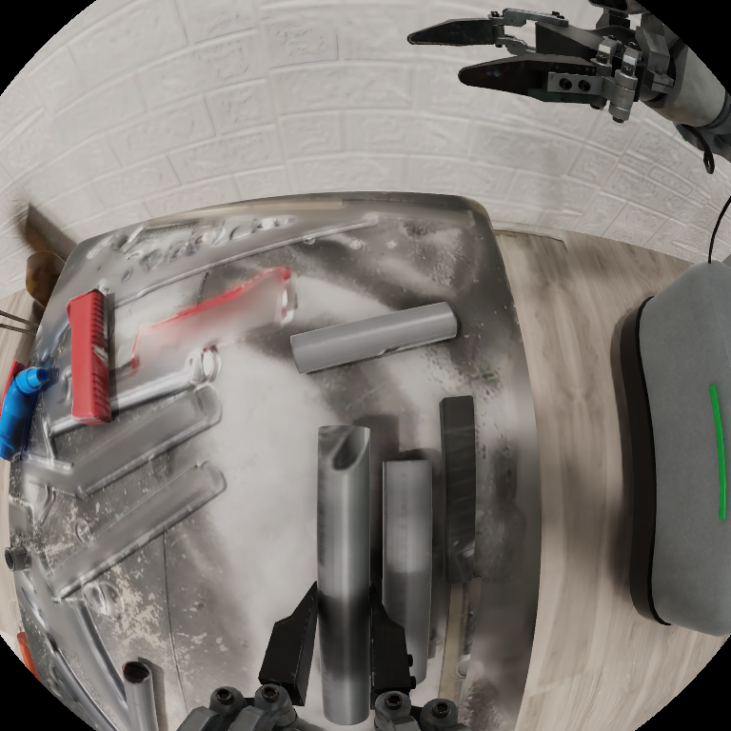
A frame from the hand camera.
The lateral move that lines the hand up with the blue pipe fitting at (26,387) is 282 mm left.
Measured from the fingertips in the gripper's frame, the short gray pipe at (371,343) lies 13 mm right, 105 mm up and 58 mm forward.
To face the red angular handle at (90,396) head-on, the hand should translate 175 mm left and 74 mm up.
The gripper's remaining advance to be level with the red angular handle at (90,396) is 43 mm.
